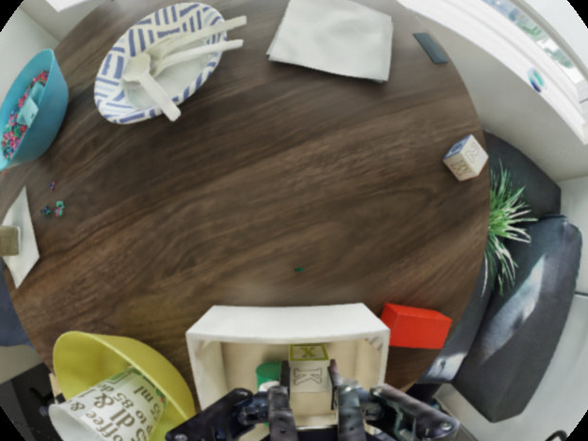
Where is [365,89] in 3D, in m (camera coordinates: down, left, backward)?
(-0.127, -0.070, -0.204)

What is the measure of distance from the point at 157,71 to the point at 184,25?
0.071m

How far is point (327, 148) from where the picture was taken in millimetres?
201

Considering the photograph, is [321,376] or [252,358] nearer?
[321,376]

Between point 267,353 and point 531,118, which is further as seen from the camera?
point 531,118

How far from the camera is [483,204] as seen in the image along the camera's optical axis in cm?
20.1

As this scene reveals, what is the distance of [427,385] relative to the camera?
1218 mm

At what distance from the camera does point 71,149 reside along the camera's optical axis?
0.650ft

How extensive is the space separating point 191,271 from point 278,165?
0.119m

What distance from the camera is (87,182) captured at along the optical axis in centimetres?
19.7

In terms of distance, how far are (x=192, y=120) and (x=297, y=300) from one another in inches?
7.47

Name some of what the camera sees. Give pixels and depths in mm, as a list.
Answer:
- pale utensil (142, 70): 187 mm
- white napkin (324, 23): 195 mm
- blue bowl (54, 99): 158 mm
- potted plant (501, 223): 650 mm
- red block (427, 322): 167 mm
- wooden letter cube (465, 156): 172 mm

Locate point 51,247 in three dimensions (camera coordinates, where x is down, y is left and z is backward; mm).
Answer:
(35, 309, -193)

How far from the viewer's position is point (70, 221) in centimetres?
19.5

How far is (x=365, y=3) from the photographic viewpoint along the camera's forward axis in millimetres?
209

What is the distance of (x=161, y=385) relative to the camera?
131 millimetres

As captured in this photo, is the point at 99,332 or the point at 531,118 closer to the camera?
the point at 99,332

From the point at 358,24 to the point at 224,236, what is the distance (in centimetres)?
26.2
